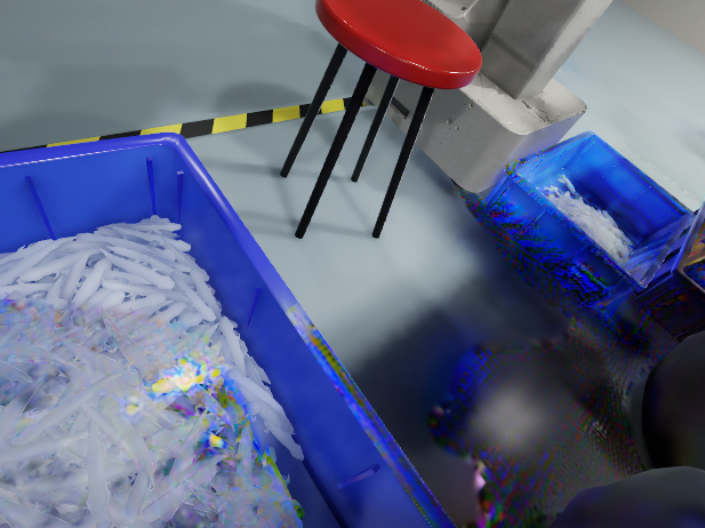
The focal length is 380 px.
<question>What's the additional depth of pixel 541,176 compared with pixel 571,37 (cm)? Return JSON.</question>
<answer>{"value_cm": 36.5}</answer>
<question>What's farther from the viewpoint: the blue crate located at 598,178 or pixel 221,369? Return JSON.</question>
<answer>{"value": "blue crate located at 598,178"}</answer>
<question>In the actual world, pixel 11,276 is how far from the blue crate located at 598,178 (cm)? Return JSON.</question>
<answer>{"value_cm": 156.8}</answer>
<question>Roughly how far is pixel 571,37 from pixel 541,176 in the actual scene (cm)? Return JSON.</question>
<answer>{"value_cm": 45.4}</answer>
